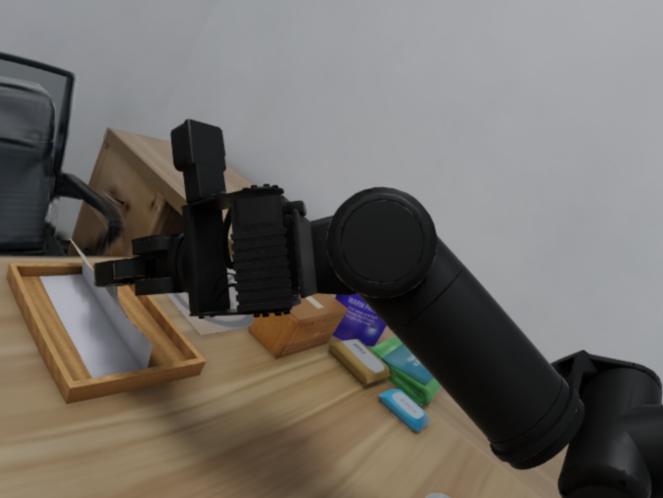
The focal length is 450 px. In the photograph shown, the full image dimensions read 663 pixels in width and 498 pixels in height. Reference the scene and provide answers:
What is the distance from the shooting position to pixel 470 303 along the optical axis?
0.986ft

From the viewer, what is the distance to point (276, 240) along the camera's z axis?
12.83 inches

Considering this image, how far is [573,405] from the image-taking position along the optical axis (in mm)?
290

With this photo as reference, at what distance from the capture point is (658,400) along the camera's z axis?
0.291 meters

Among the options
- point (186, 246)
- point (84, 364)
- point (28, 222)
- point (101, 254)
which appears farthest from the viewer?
point (101, 254)

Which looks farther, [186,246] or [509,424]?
[186,246]

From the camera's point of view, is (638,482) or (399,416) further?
(399,416)

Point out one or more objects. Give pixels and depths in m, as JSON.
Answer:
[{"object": "white sticker sheet", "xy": [108, 333], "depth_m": 0.497}, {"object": "long tan package", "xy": [349, 350], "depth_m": 0.748}, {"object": "wooden tray", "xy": [55, 356], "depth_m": 0.398}]

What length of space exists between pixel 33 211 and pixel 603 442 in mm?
1271

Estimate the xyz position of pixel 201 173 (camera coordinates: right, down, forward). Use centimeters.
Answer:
(-11.0, -6.5, 36.7)

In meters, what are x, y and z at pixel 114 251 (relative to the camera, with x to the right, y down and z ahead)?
(-0.574, 0.009, 1.094)

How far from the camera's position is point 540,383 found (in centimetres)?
29.2

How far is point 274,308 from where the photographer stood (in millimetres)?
323

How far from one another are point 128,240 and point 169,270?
96.0cm

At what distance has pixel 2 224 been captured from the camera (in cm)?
94.2

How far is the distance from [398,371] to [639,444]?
1.775 feet

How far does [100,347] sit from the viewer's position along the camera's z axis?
1.538 feet

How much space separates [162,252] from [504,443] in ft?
1.075
